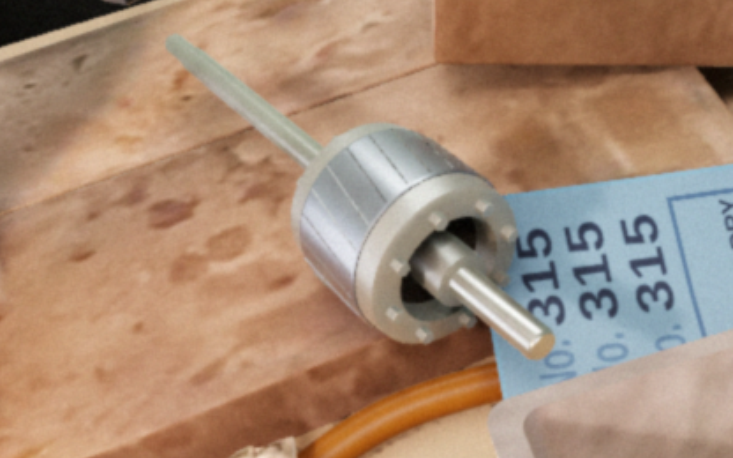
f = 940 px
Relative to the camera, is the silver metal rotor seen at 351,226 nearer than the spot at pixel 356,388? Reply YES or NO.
YES
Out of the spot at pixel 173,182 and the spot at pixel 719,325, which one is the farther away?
spot at pixel 173,182
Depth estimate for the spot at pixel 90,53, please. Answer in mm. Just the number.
380
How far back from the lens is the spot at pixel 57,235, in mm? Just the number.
304
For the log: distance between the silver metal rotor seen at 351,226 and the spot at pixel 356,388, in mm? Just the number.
56
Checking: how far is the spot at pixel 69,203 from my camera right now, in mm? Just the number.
314
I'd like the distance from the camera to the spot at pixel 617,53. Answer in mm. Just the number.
278
